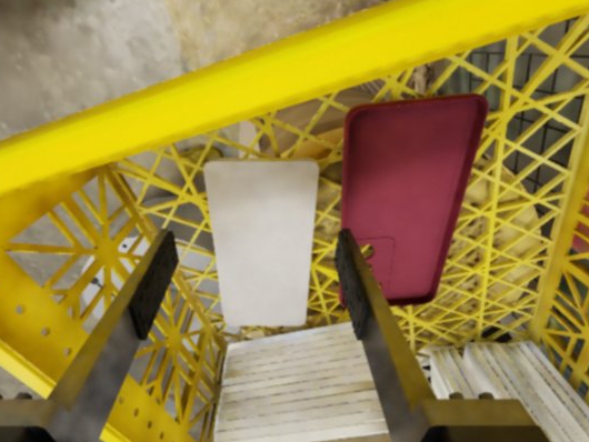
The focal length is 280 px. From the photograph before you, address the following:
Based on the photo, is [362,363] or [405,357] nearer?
[405,357]

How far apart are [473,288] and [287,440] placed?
8.04 inches

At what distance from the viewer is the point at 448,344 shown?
0.307m

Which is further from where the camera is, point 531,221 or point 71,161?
point 531,221

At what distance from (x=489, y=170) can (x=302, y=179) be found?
123mm

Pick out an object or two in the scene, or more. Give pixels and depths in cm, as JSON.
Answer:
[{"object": "thin white slab", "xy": [278, 441], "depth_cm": 21.1}, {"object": "maroon phone case", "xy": [382, 164], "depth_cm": 18.5}, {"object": "white rectangular slab", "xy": [266, 255], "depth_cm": 21.5}, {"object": "yellow plastic crate", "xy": [11, 181], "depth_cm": 6.6}]

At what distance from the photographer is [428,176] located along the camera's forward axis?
19.2cm

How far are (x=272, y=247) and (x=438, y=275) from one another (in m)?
0.134

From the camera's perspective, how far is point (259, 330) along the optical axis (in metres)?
0.284

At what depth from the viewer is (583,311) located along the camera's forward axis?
0.229 metres

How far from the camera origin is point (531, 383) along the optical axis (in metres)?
0.267

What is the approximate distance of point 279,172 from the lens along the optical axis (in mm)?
178

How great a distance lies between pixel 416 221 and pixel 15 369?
23.3 centimetres

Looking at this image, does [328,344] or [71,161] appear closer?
[71,161]

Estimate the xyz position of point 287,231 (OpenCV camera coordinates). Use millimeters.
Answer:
(-6, 7, 203)

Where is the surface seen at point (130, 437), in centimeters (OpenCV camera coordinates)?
(-8.9, 11.6, 15.1)

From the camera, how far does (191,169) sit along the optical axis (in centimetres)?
86.0

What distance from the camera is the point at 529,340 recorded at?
0.981ft
